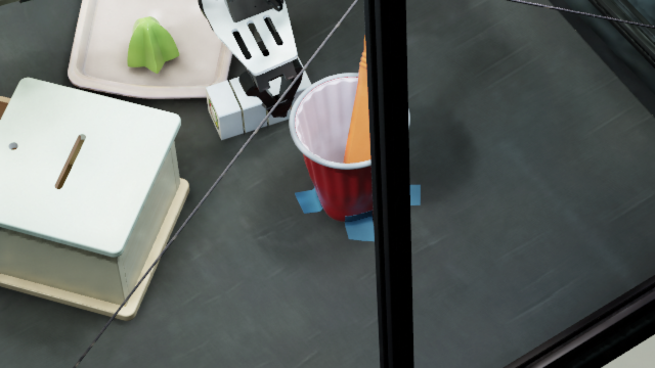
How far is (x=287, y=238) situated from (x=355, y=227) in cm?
6.2

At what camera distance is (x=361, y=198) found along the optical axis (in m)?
2.130

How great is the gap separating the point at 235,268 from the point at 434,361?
0.198m

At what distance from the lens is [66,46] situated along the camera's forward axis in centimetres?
229.6

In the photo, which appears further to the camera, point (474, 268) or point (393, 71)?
point (474, 268)

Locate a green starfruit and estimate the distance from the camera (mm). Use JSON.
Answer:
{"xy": [157, 51], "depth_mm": 2254}

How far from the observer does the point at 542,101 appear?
2239 millimetres

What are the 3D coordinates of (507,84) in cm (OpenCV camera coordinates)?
(16.5, -9.2, 225.2)

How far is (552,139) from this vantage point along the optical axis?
2214 mm

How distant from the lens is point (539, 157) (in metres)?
2.203

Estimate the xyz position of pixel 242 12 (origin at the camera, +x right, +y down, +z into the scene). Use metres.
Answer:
(-0.073, -0.147, 2.101)

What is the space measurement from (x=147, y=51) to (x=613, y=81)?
1.408ft

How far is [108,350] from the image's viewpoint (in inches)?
82.79

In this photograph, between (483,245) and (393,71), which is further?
(483,245)

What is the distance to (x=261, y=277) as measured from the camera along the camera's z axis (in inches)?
84.24

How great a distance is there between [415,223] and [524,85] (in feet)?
0.601

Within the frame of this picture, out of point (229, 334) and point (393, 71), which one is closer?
point (393, 71)

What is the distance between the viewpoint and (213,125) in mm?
2237
